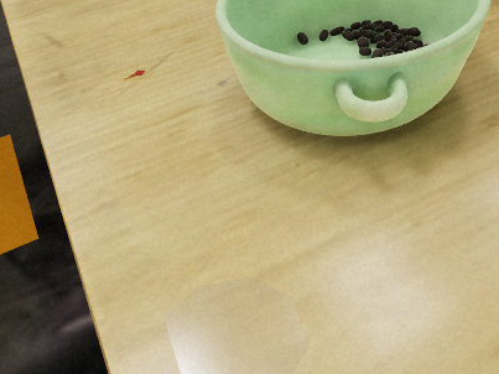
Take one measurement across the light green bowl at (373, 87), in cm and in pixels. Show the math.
True span ≈ 13.1 cm
Edge pixels: (225, 46), (473, 46)
Span in the image = 473 − 225 = 248 px
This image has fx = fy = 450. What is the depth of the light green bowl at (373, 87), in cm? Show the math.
Distance from the camera = focal length × true span ÷ span in the image = 450 × 13.1 ÷ 248 = 23.8 cm
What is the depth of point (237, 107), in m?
0.299
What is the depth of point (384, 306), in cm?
19.9
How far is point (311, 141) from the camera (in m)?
0.271
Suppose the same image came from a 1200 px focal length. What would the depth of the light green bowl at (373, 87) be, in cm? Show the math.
Distance from the camera = focal length × true span ÷ span in the image = 1200 × 13.1 ÷ 248 = 63.4 cm
